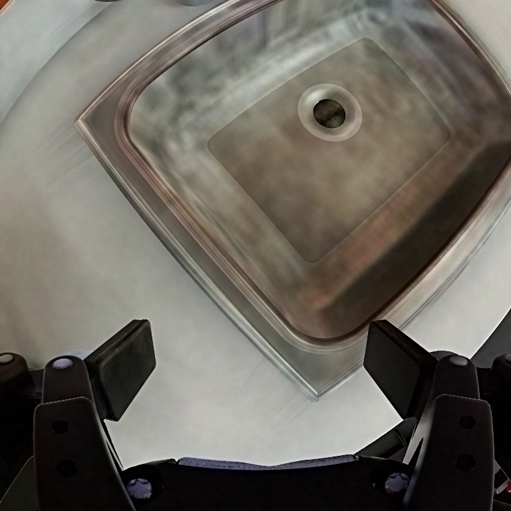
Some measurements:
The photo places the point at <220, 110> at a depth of 28.9 centimeters.
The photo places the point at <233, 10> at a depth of 17.1 centimeters.
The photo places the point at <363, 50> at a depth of 27.8 centimeters.
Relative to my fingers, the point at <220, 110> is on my left.
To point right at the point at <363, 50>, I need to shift 16.0 centimeters to the right and 32.0 centimeters up.
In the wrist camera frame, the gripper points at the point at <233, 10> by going up.
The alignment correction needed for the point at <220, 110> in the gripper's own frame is 4.7 centimeters to the left and 19.5 centimeters up.
